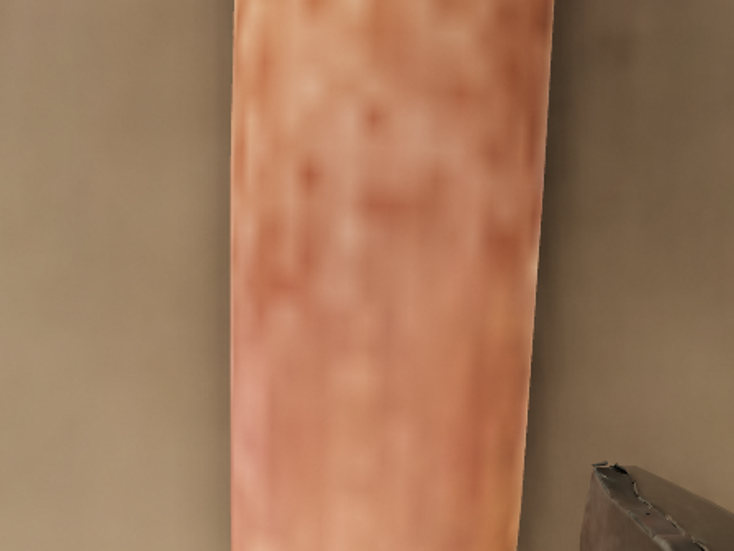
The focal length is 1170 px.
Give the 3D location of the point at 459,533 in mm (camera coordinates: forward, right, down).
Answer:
(94, 7, 21)

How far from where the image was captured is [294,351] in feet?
0.305

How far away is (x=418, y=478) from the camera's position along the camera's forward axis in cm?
9.2

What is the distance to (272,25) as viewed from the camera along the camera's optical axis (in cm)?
9.3

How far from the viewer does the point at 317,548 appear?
0.093 m

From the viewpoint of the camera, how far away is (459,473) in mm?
94

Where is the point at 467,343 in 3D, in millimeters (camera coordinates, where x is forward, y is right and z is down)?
(93, 8, 5)

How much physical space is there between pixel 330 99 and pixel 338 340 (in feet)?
0.061

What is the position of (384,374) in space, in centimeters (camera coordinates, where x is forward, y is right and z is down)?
(9.1, 0.1, 0.8)

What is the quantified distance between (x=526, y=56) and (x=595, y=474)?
34 mm

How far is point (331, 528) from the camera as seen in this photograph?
0.303 ft

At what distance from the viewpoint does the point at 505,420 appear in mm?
97

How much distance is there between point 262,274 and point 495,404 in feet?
0.071

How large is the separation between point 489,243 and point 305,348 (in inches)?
0.66

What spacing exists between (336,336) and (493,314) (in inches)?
0.51

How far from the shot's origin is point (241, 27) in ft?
0.319

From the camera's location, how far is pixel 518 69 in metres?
0.094
